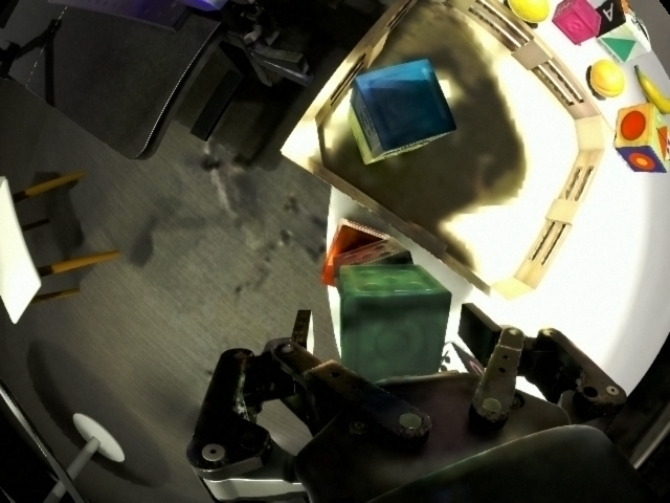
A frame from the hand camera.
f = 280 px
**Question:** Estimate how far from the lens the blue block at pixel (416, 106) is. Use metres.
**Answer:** Along the camera's viewing axis, the blue block at pixel (416, 106) is 0.16 metres out.

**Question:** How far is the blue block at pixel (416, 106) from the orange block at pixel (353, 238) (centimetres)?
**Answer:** Between the blue block at pixel (416, 106) and the orange block at pixel (353, 238), the distance is 12 centimetres.

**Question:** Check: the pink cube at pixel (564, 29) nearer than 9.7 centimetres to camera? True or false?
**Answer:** false

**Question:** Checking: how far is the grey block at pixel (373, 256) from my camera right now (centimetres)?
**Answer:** Measured from the camera, the grey block at pixel (373, 256) is 20 centimetres away.

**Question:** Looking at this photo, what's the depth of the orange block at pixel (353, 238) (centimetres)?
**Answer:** In camera coordinates, the orange block at pixel (353, 238) has a depth of 23 centimetres.

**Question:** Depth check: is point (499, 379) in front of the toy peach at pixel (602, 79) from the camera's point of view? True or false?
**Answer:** true

